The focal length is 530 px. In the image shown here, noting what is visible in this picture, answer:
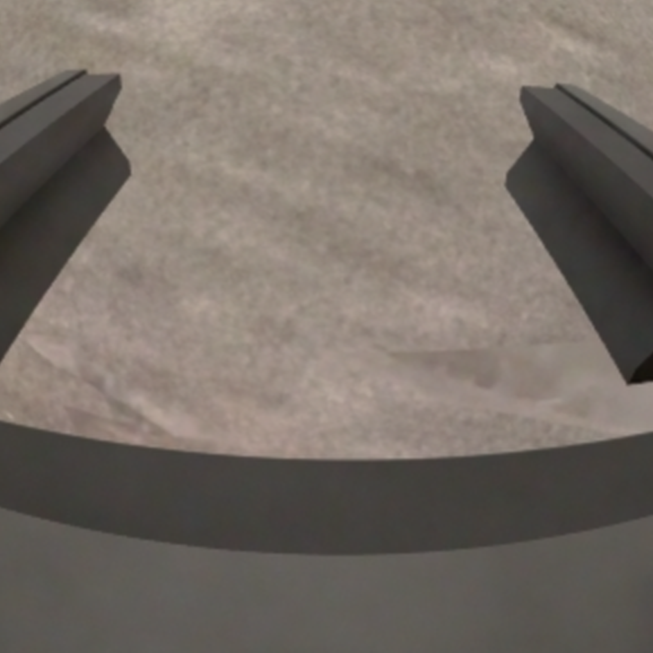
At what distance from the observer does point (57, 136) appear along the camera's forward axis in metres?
0.065

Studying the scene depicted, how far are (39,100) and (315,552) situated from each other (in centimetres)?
7.9

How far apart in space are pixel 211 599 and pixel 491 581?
0.036 ft

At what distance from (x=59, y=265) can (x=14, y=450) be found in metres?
0.055

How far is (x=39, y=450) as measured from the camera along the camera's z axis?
24 millimetres

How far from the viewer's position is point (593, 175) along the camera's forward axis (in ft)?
0.214

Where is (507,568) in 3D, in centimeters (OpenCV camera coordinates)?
(0.7, 1.1, 2.0)

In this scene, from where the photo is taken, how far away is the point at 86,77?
0.267ft

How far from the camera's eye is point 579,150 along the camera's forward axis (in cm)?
6.7

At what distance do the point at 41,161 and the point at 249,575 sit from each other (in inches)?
2.55

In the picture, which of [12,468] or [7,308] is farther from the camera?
[7,308]

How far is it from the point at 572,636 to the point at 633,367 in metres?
0.047

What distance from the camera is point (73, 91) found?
0.075 m

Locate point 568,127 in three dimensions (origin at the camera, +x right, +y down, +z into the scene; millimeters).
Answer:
(37, -28, 69)

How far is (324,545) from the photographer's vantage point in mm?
22

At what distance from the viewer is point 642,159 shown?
2.34 inches

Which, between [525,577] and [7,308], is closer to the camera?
[525,577]

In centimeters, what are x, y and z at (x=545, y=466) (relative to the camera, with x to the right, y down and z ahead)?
(1.1, 0.7, 2.5)

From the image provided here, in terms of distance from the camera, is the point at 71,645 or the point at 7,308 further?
the point at 7,308

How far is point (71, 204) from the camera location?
0.249 ft

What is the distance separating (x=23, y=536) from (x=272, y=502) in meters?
0.011
